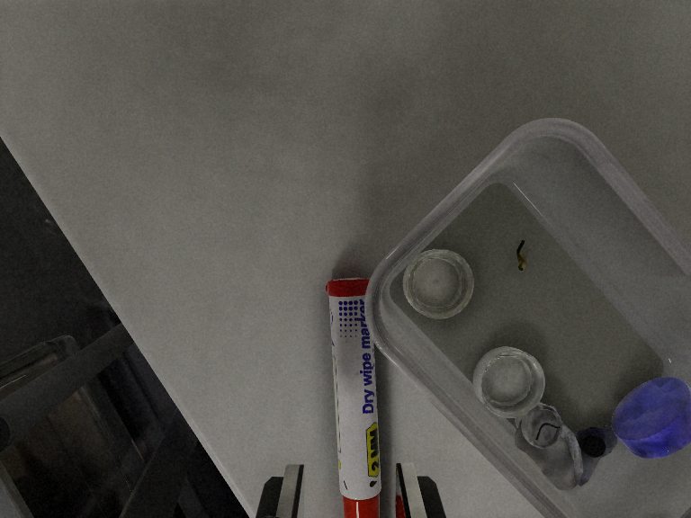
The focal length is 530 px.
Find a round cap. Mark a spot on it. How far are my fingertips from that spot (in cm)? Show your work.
Where the fingertips would meet: at (349, 484), depth ≈ 19.8 cm
Round cap: at (437, 273), depth ≈ 24.8 cm
Ahead = object depth − fingertip depth = 24.8 − 19.8 = 5.0 cm
Right of the fingertips ≈ 4.2 cm
Down from the fingertips ≈ -7.7 cm
Distance = √(ahead² + right² + down²) = √(5.0² + 4.2² + (-7.7)²) = 10.1 cm
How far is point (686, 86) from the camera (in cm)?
26.3
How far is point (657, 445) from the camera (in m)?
0.231
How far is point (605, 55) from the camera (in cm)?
25.6
